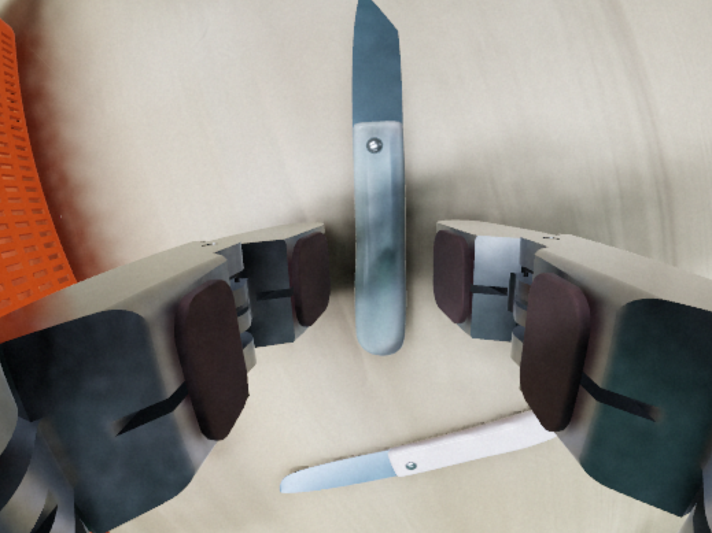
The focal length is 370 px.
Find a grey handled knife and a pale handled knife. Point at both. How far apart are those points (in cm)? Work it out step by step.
Grey handled knife: at (380, 147), depth ≈ 13.6 cm
Pale handled knife: at (431, 450), depth ≈ 17.9 cm
Difference in the image plane ≈ 14.2 cm
Depth difference = 17.9 - 13.6 = 4.3 cm
Distance = √(difference in the image plane² + depth difference²) = √(14.2² + 4.3²) = 14.8 cm
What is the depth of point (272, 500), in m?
0.20
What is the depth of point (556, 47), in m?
0.13
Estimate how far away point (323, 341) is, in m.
0.17
